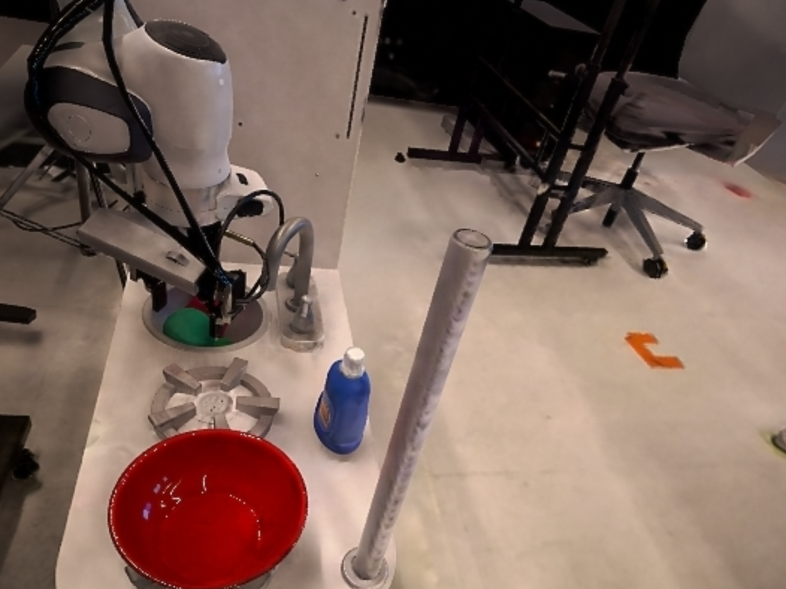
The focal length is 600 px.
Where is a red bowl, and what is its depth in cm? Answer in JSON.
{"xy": [244, 522], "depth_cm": 54.6}
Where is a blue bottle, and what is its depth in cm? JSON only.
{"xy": [330, 419], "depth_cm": 63.4}
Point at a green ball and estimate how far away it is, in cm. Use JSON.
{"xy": [193, 319], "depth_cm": 75.6}
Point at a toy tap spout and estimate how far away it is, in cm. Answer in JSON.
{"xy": [284, 235], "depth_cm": 69.0}
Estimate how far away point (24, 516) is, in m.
0.992
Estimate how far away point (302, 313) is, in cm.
74.1
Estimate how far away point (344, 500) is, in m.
0.618
